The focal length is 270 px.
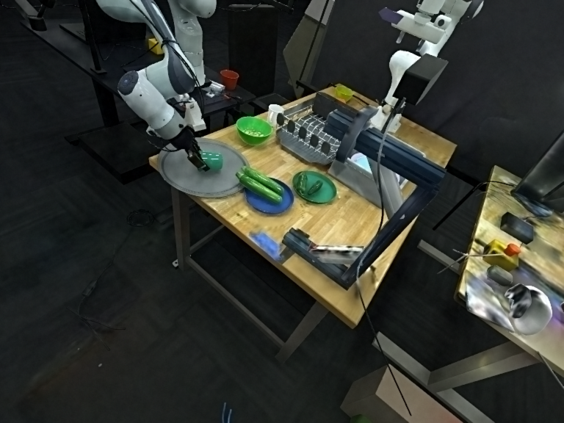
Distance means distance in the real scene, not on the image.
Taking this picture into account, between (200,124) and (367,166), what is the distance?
0.80m

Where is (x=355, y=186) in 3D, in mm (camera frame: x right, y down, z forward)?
(301, -105, 1110)

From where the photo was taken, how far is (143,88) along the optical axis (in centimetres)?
69.6

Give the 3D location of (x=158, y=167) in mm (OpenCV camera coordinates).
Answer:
(-435, -154, 947)

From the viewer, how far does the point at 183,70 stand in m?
0.74

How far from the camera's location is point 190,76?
0.76 m

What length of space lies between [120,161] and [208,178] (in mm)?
1175

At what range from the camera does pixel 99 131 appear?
194.6 cm

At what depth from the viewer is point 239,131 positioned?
1.13 m

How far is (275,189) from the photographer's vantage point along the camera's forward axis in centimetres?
97.0

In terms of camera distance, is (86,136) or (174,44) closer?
(174,44)

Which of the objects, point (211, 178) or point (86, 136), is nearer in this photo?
point (211, 178)

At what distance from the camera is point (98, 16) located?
4.485 ft

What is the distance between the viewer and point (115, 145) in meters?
1.89

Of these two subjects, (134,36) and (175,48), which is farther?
(134,36)

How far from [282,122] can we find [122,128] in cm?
150.3

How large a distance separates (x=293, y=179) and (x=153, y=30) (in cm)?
63.2
